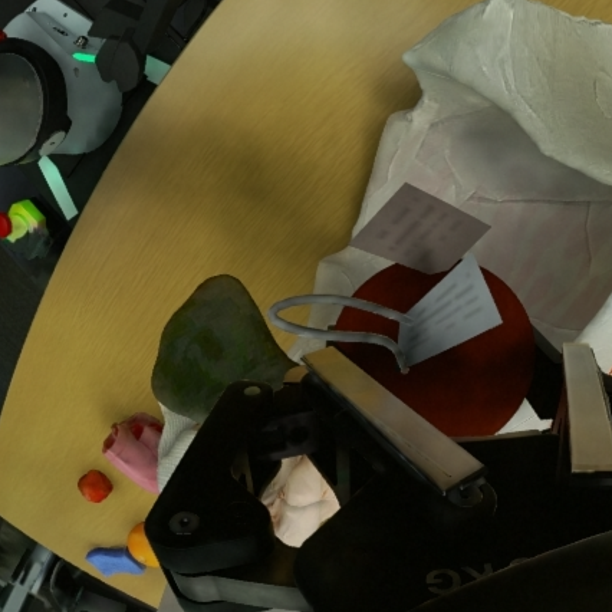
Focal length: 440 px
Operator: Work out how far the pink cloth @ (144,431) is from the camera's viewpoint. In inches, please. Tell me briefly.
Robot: The scene depth at the pink cloth @ (144,431) is 19 in.
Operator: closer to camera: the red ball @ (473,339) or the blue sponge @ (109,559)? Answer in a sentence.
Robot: Between the red ball @ (473,339) and the blue sponge @ (109,559), the one that comes first in depth is the red ball.
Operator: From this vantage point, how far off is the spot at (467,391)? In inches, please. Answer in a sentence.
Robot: From the viewpoint of this photo, the spot at (467,391) is 5 in away.
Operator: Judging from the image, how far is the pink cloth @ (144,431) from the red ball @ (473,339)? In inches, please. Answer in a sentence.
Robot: The distance separating the pink cloth @ (144,431) and the red ball @ (473,339) is roughly 18 in.
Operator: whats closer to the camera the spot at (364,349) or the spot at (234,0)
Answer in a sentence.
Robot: Of the spot at (234,0) and the spot at (364,349), the one nearer the lens is the spot at (364,349).
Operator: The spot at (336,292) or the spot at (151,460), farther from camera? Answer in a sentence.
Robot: Comparing the spot at (151,460) and the spot at (336,292), the more distant object is the spot at (151,460).
